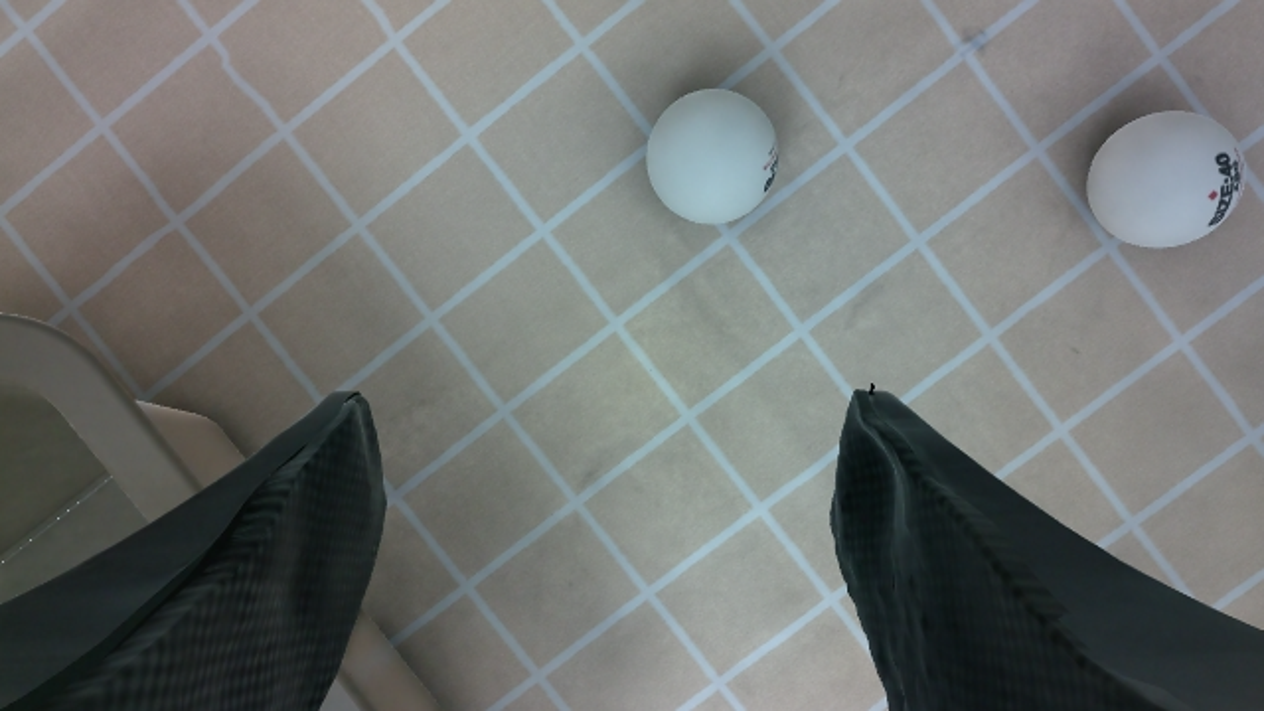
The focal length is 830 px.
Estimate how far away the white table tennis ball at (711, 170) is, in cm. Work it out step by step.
Actual size ≈ 3.9 cm
Endpoints: (711, 89), (711, 223)
Size in the image = 223 − 89 = 134 px
Depth = focal length × actual size / size in the image = 830 × 3.9 / 134 = 24.2 cm
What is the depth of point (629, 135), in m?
0.275
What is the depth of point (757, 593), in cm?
28.4
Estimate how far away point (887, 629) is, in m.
0.099
